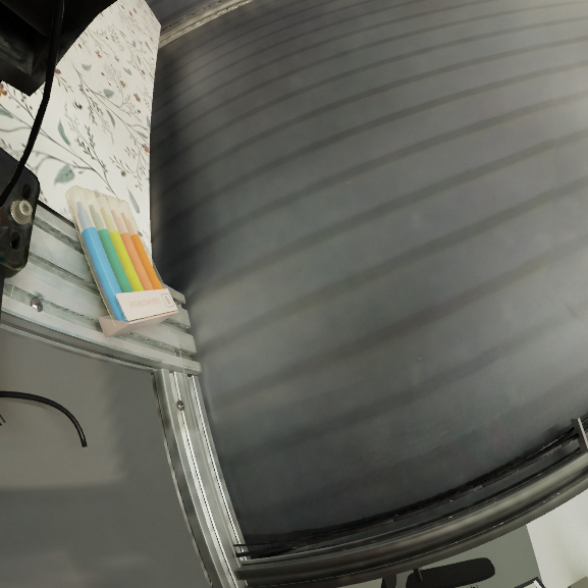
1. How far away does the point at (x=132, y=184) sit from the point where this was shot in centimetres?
Looking through the camera, the point at (x=132, y=184) is about 33.5 cm away.
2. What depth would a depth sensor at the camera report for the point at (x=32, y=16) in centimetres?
The distance between the camera and the point at (x=32, y=16) comes out to 7.0 cm.
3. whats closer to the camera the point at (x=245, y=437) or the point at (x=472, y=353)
Depth-wise, of the point at (x=245, y=437) and the point at (x=472, y=353), the nearer is the point at (x=472, y=353).
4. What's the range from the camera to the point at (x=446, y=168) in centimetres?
Measured from the camera, the point at (x=446, y=168) is 31.0 cm away.
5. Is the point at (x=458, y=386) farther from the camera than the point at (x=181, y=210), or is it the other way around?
Depth comparison of the point at (x=458, y=386) and the point at (x=181, y=210): the farther is the point at (x=181, y=210).
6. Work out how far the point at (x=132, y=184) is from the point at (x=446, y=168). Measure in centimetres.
Going straight from the point at (x=132, y=184) to the point at (x=446, y=168) covers 33.0 cm.
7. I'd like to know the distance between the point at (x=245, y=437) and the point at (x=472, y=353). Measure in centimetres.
The distance of the point at (x=245, y=437) from the point at (x=472, y=353) is about 21.5 cm.
